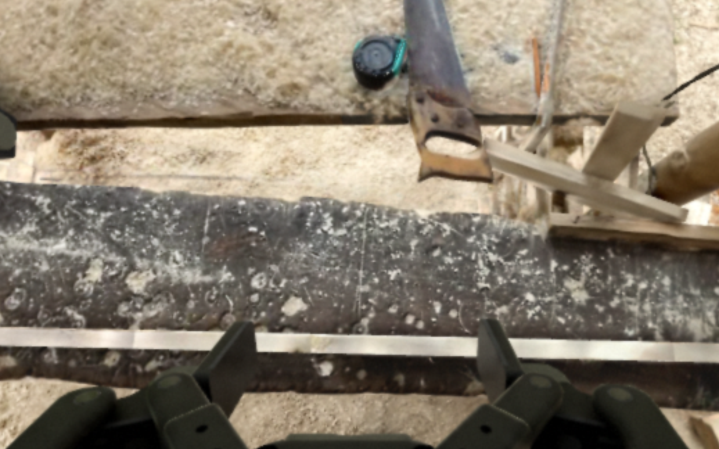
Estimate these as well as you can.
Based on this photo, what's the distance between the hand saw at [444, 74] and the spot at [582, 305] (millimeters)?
401mm
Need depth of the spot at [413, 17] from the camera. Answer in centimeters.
64.2cm
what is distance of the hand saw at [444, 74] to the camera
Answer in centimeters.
61.3cm
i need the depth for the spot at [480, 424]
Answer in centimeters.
8.2cm
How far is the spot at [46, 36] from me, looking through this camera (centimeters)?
69.6cm
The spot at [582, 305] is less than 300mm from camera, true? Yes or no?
no
